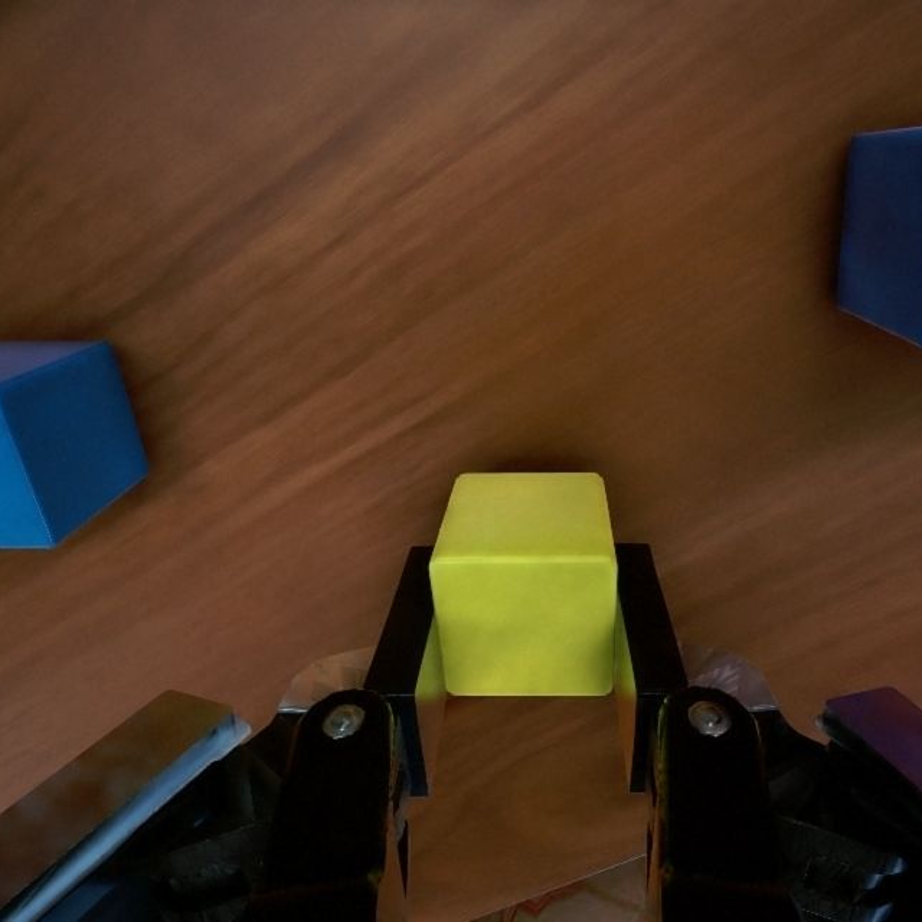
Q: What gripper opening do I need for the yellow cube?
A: about 28 mm
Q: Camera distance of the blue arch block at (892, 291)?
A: about 94 mm
